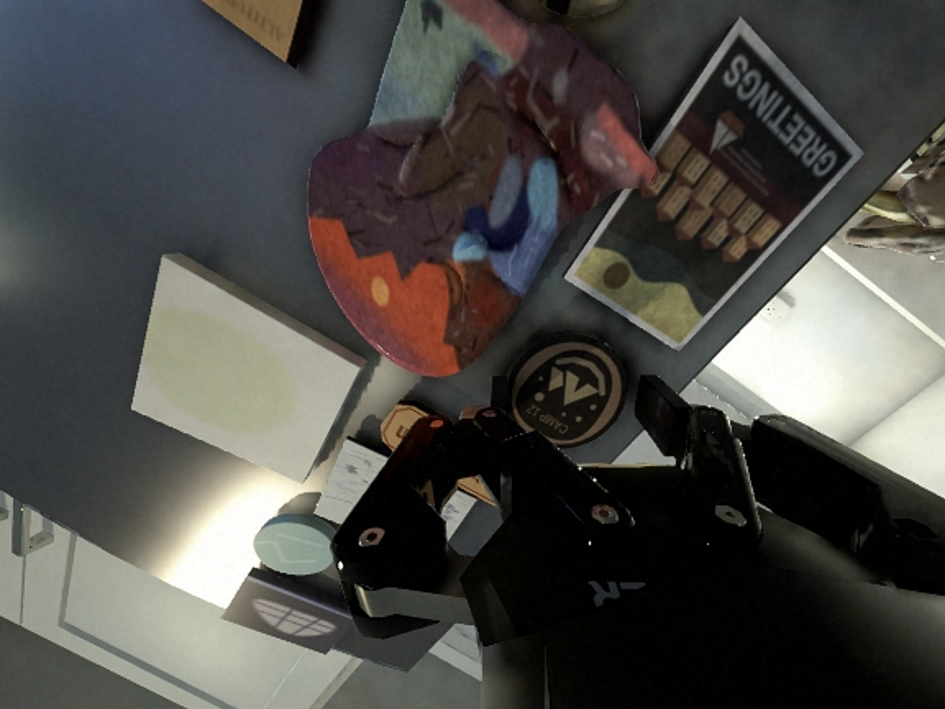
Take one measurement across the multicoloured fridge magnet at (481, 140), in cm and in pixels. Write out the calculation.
Real size ≈ 12.4 cm
Opposite edges: (329, 289), (583, 41)
Apparent size = √((583 − 329)² + (289 − 41)²) = 355 px
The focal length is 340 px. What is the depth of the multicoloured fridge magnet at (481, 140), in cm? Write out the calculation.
Depth = focal length × real size ÷ apparent size = 340 × 12.4 ÷ 355 = 11.9 cm
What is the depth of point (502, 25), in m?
0.11
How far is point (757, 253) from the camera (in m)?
0.14
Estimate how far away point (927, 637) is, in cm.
3.3
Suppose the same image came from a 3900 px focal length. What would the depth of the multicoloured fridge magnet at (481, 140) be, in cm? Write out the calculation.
Depth = focal length × real size ÷ apparent size = 3900 × 12.4 ÷ 355 = 136.2 cm
